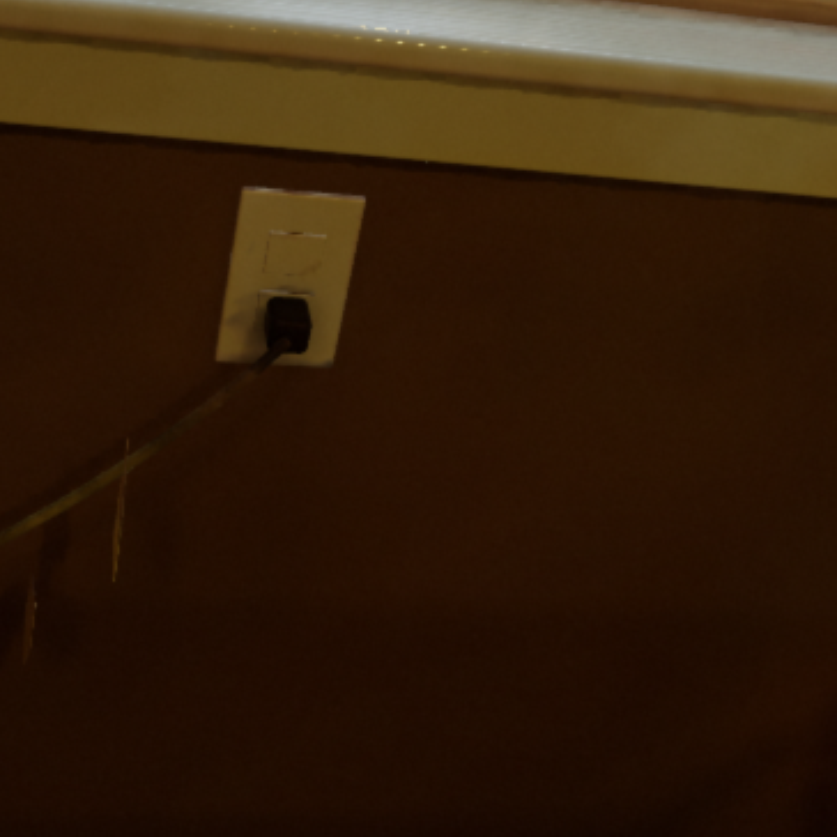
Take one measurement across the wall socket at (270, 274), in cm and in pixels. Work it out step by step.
Physical size ≈ 7.1 cm
Edge pixels: (228, 268), (347, 287)
Apparent size = √((347 - 228)² + (287 - 268)²) = 121 px
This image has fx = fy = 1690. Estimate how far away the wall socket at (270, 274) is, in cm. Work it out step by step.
Depth = focal length × physical size / apparent size = 1690 × 7.1 / 121 = 99.2 cm
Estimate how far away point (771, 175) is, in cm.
99.1
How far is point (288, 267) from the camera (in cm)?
97.4
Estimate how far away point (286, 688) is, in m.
1.153
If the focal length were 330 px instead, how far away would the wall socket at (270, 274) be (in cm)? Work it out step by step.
Depth = focal length × physical size / apparent size = 330 × 7.1 / 121 = 19.4 cm
